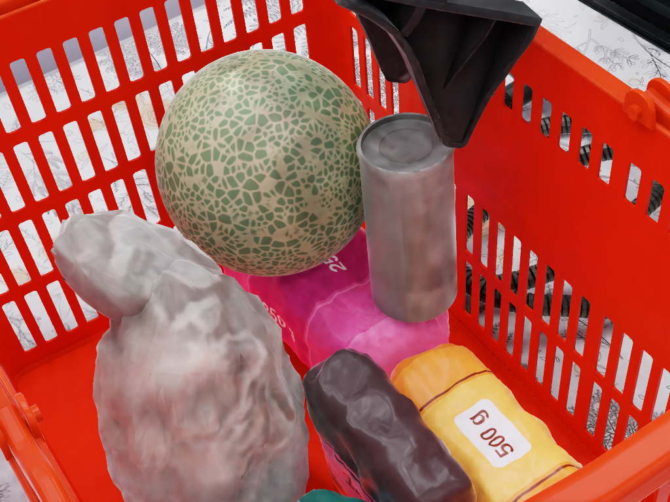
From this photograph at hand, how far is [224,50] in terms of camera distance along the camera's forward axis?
79.9 cm

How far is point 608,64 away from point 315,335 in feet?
1.309

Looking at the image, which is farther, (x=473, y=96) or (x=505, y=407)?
(x=505, y=407)

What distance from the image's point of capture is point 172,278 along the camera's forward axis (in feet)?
2.023

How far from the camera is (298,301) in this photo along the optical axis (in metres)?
0.775

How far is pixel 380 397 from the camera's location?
65.2cm

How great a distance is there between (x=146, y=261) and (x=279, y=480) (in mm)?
141

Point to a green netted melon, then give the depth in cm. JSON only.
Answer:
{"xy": [296, 200], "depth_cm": 70.3}

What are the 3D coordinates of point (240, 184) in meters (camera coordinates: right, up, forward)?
(-0.050, 0.036, 0.699)

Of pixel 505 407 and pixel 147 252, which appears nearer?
pixel 147 252

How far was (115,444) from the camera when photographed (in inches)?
25.51

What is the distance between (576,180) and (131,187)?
293 mm

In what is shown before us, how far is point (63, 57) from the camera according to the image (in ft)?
2.450

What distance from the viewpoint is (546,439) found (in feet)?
2.176

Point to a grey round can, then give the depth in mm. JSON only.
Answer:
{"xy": [409, 150], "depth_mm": 687}

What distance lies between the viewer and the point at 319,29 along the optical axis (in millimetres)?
827

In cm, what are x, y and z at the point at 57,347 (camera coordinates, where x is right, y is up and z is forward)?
(-17.8, -6.2, 84.2)

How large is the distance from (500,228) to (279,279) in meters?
0.189

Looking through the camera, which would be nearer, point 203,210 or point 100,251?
point 100,251
